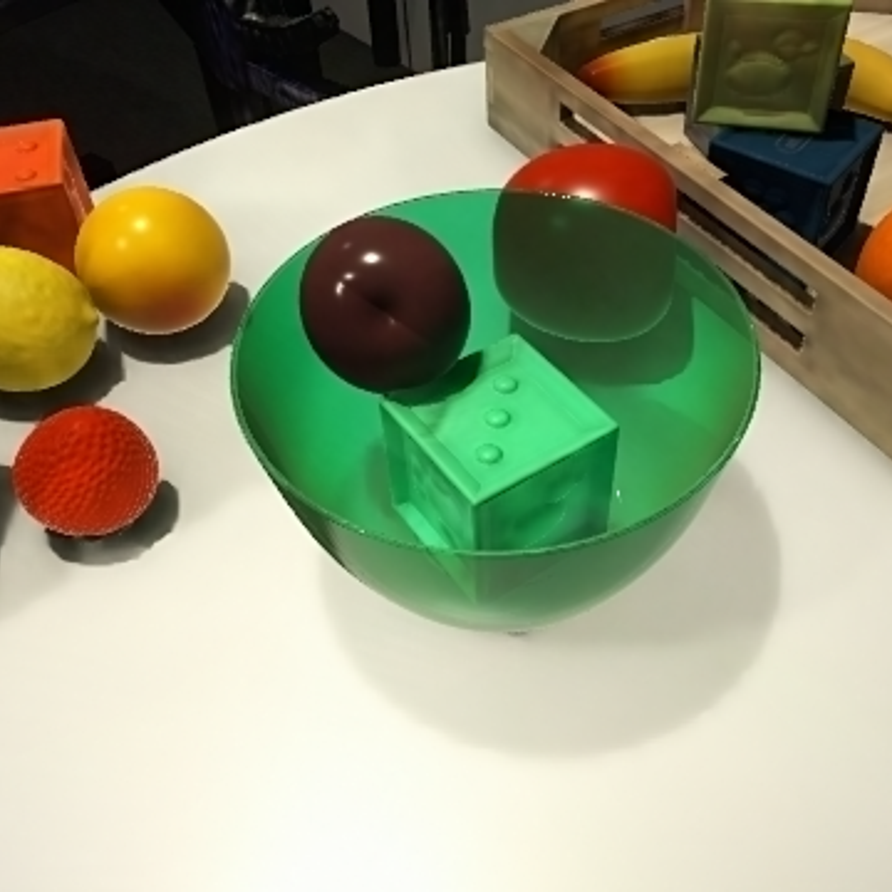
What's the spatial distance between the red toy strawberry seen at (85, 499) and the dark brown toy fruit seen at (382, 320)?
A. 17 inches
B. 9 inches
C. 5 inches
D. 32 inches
C
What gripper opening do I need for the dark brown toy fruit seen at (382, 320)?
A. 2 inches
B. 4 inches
A
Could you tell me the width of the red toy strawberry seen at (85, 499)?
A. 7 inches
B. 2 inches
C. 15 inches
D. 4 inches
B
